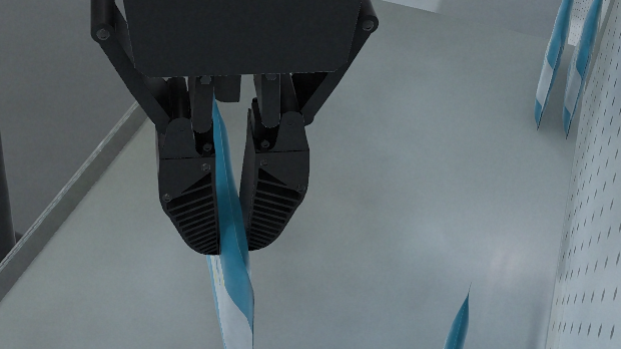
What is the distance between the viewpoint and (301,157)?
0.386 m

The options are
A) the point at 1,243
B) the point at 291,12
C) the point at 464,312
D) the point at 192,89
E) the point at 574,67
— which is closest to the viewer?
the point at 291,12

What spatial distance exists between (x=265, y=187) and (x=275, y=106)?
0.147ft

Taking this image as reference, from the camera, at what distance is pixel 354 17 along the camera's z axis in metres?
0.329

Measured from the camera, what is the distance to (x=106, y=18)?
33.4cm

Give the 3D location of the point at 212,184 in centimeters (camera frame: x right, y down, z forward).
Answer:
(-4.0, 0.4, 38.6)

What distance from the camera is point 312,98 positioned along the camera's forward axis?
370 mm

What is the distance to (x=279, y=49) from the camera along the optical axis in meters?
0.333

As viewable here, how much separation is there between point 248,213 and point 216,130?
0.064m

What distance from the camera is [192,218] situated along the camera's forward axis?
0.400m

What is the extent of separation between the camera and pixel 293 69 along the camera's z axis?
339 millimetres

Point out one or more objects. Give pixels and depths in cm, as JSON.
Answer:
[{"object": "wipe packet", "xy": [555, 61], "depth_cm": 76.3}]

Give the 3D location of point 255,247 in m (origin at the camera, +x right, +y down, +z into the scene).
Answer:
(-0.024, 0.032, 0.417)

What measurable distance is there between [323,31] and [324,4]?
11 millimetres

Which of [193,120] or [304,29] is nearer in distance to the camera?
[304,29]

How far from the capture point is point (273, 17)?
1.061ft

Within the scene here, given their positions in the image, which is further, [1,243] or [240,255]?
[1,243]

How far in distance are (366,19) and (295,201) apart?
90 mm
